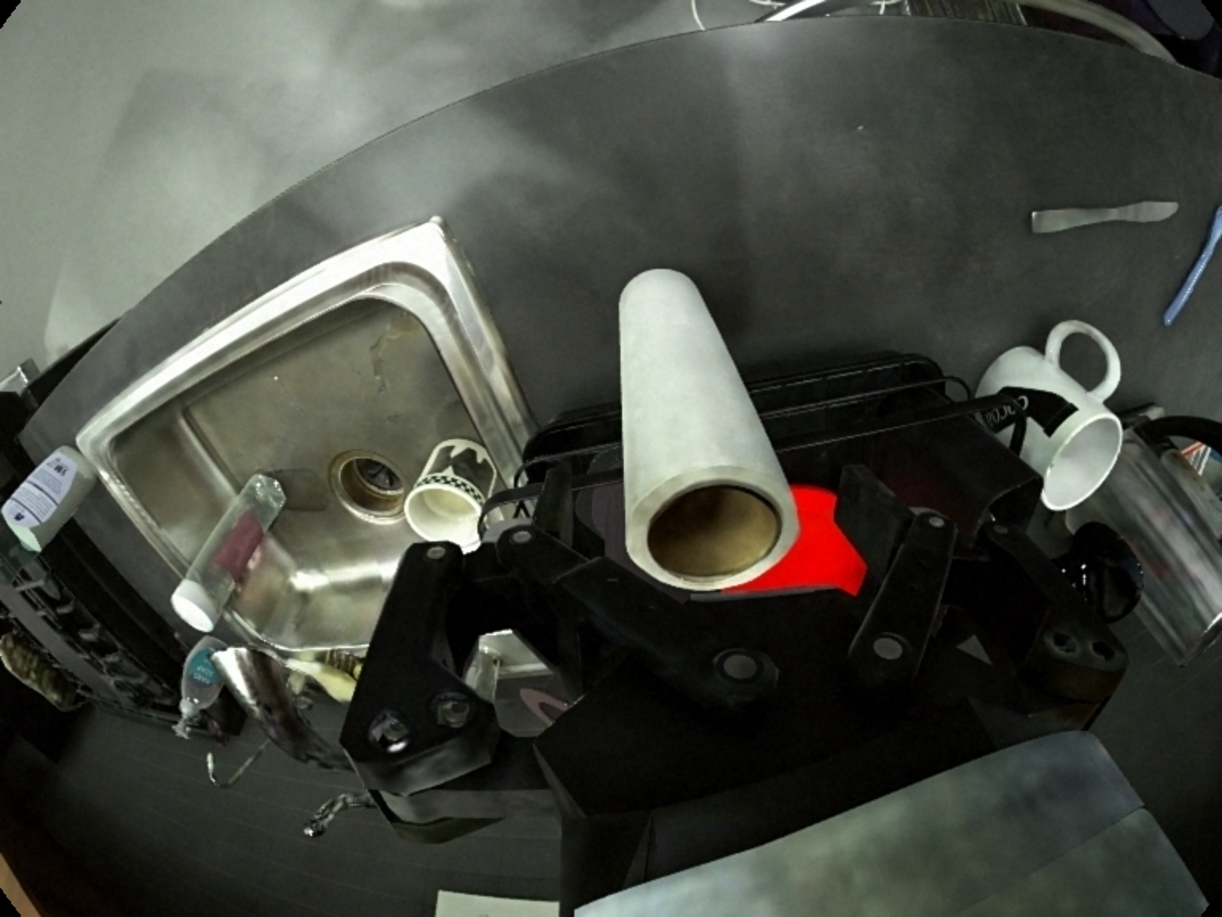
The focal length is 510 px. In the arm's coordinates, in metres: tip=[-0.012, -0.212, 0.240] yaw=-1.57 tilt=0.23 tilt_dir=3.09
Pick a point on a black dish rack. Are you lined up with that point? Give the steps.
Black dish rack: pixel (955, 409)
Where the gripper would land: (660, 297)
Gap right in the picture ≈ 0.139 m
Gap up in the picture ≈ -0.004 m
Picture right, in the arm's axes = (cos(yaw), sin(yaw)) = (cos(-1.57), sin(-1.57)) = (0.001, -1.000)
Picture up, in the arm's axes = (-sin(yaw), cos(yaw)) = (1.000, 0.001)
Move = gap right × picture right + gap up × picture up = 0.139 × (0.001, -1.000) + (-0.004) × (1.000, 0.001) = (-0.004, -0.139) m
New position = tip + move = (-0.012, -0.212) + (-0.004, -0.139) = (-0.016, -0.351) m
Distance to move = √((-0.004)² + (-0.139)²) = 0.139 m
Lined up (within 0.02 m)? 0.139 ≥ 0.02, so no
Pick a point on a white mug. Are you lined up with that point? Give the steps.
White mug: pixel (1081, 422)
Where the gripper would land: (660, 297)
Gap right in the picture ≈ 0.281 m
Gap up in the picture ≈ -0.021 m
Picture right, in the arm's axes = (cos(yaw), sin(yaw)) = (cos(-1.57), sin(-1.57)) = (0.001, -1.000)
Picture up, in the arm's axes = (-sin(yaw), cos(yaw)) = (1.000, 0.001)
Move = gap right × picture right + gap up × picture up = 0.281 × (0.001, -1.000) + (-0.021) × (1.000, 0.001) = (-0.021, -0.281) m
New position = tip + move = (-0.012, -0.212) + (-0.021, -0.281) = (-0.033, -0.493) m
Distance to move = √((-0.021)² + (-0.281)²) = 0.282 m
Lined up (within 0.02 m)? 0.282 ≥ 0.02, so no
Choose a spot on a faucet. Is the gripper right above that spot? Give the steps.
Faucet: pixel (291, 728)
Where the gripper would land: (660, 297)
Gap right in the picture ≈ -0.268 m
Gap up in the picture ≈ -0.229 m
Picture right, in the arm's axes = (cos(yaw), sin(yaw)) = (cos(-1.57), sin(-1.57)) = (0.001, -1.000)
Picture up, in the arm's axes = (-sin(yaw), cos(yaw)) = (1.000, 0.001)
Move = gap right × picture right + gap up × picture up = -0.268 × (0.001, -1.000) + (-0.229) × (1.000, 0.001) = (-0.229, 0.268) m
New position = tip + move = (-0.012, -0.212) + (-0.229, 0.268) = (-0.241, 0.056) m
Distance to move = √((-0.229)² + 0.268²) = 0.353 m
Lined up (within 0.02 m)? 0.353 ≥ 0.02, so no
